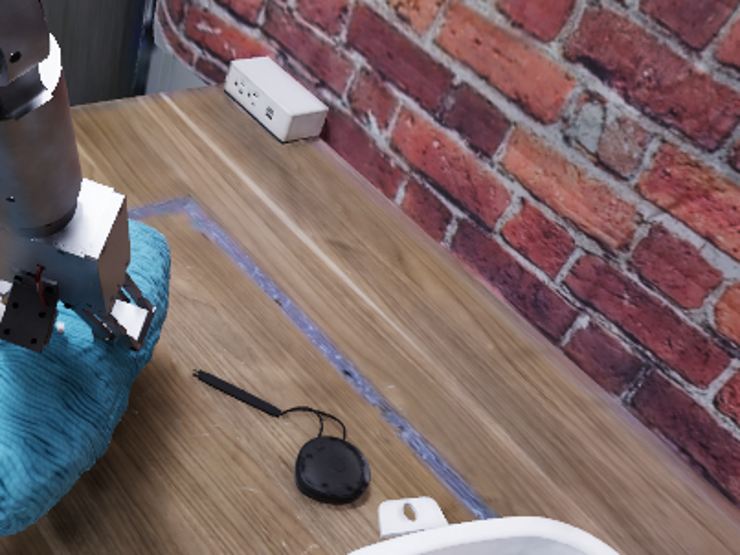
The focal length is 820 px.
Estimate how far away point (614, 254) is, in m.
0.882
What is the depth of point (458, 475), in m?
0.796
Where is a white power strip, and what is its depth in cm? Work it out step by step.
Pixel: (280, 98)
Edge pixels: (231, 62), (316, 135)
Apparent size = sqrt((316 - 231)^2 + (135 - 62)^2) = 112 px
Actual size: about 15.6 cm
Distance = focal length * actual size / apparent size = 820 * 15.6 / 112 = 114.2 cm
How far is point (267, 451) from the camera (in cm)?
75.8
